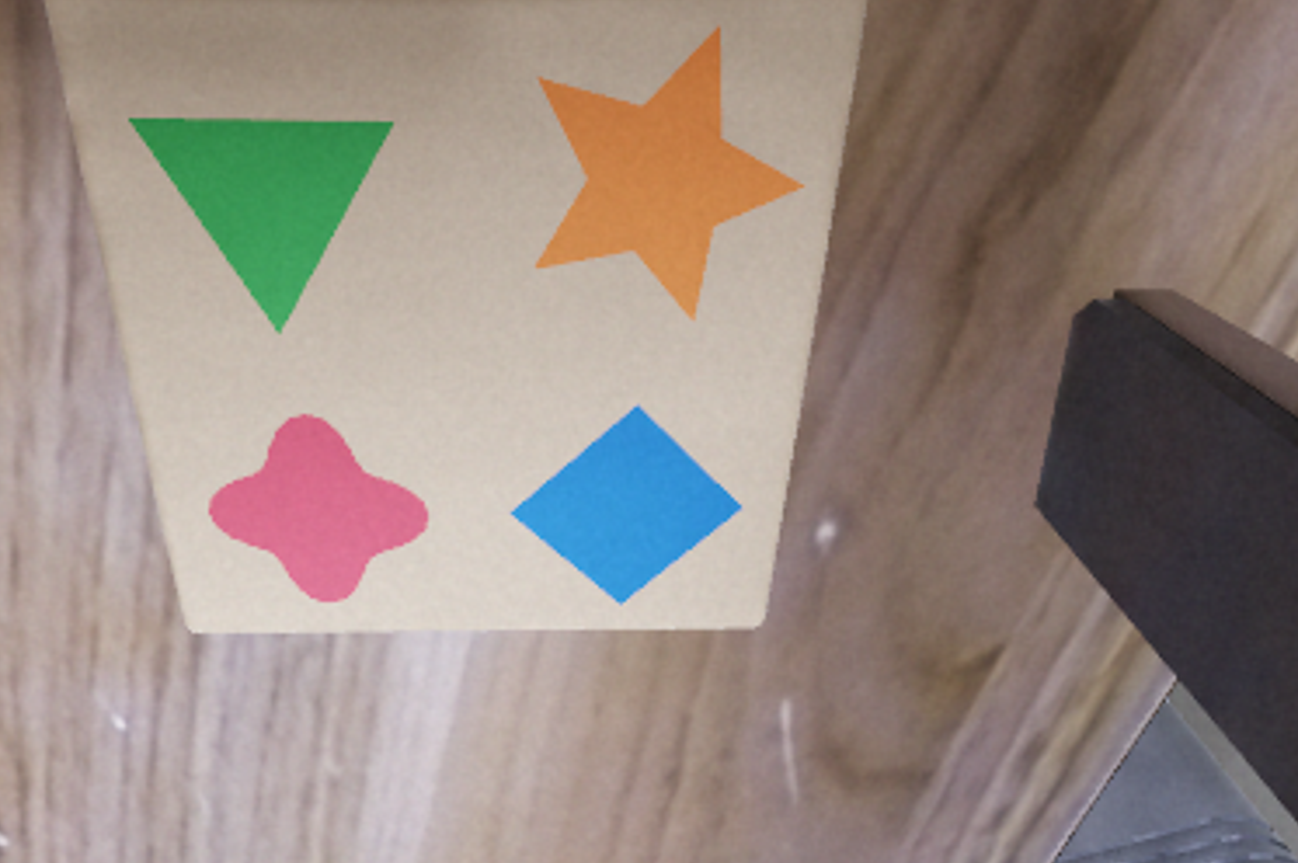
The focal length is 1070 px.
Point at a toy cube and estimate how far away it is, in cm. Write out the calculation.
Position in the image: (468, 394)
Opposite edges: (105, 278), (821, 272)
Apparent size = √((821 − 105)² + (278 − 272)²) = 716 px
Physical size ≈ 4.9 cm
Distance from the camera = focal length × physical size ÷ apparent size = 1070 × 4.9 ÷ 716 = 7.3 cm
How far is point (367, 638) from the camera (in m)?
0.152
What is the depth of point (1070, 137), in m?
0.119
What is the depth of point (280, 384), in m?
0.076
